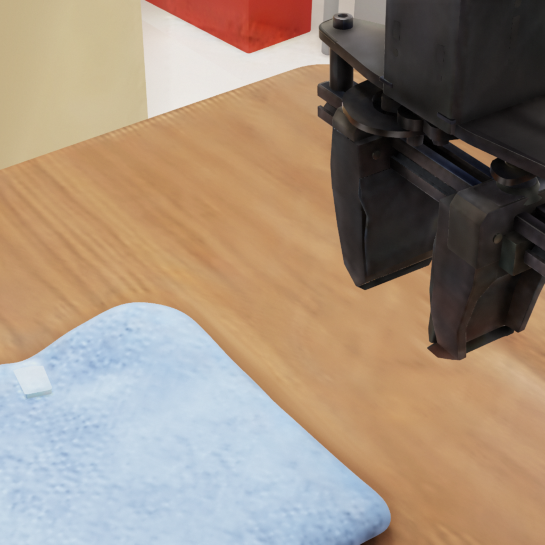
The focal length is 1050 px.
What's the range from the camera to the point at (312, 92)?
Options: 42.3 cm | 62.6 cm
62.6 cm

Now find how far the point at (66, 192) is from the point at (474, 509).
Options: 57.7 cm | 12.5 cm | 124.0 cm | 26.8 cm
26.8 cm

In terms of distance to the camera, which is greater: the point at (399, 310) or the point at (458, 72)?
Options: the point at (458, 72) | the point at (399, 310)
the point at (399, 310)

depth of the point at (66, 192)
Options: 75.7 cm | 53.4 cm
53.4 cm

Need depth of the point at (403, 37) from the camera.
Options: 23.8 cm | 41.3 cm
23.8 cm

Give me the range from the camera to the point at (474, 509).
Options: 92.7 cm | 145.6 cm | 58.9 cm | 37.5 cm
37.5 cm

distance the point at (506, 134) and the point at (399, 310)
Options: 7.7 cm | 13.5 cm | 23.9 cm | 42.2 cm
23.9 cm

